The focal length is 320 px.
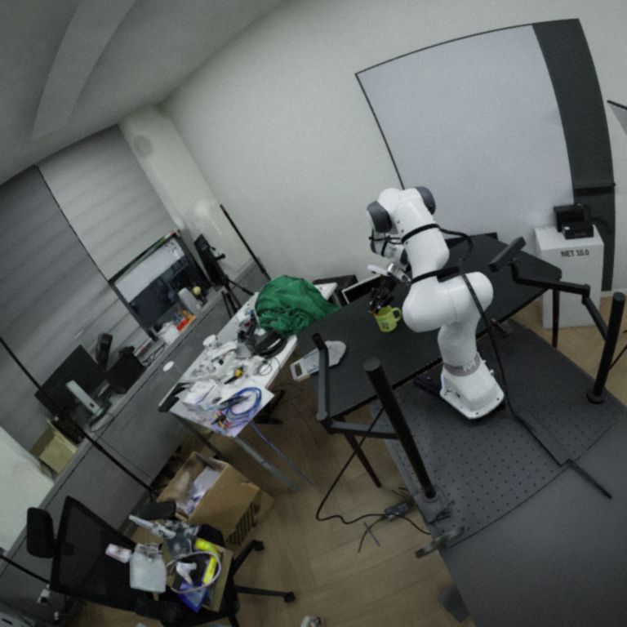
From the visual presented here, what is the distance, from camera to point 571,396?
2.387 ft

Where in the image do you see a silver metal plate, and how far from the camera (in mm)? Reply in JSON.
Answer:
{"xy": [309, 364], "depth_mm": 1469}

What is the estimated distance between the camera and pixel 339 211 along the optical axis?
242.5 cm

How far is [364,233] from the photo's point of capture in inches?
96.53

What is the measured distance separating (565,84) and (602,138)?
392mm

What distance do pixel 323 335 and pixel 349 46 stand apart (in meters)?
1.818

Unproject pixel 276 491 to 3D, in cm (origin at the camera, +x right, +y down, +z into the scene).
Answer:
(-24.0, 115.4, 182.8)

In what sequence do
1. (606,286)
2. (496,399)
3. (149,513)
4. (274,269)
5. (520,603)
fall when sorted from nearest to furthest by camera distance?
(520,603), (496,399), (149,513), (606,286), (274,269)

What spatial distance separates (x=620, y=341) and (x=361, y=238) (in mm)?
2129

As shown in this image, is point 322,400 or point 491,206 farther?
point 491,206

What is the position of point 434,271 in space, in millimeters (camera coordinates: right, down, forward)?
(303, -105, 753)

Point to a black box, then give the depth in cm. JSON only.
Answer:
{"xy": [569, 217], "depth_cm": 147.3}

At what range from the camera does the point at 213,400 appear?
163.5cm

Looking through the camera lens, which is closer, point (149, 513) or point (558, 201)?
point (149, 513)

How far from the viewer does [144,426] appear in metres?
2.132

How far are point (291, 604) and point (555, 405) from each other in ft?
5.112

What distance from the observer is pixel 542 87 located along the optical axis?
1.157 m

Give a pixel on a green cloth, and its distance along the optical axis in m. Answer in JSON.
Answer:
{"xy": [298, 311], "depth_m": 1.822}

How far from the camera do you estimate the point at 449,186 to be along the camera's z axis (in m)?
1.883

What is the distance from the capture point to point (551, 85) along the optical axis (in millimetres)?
1116
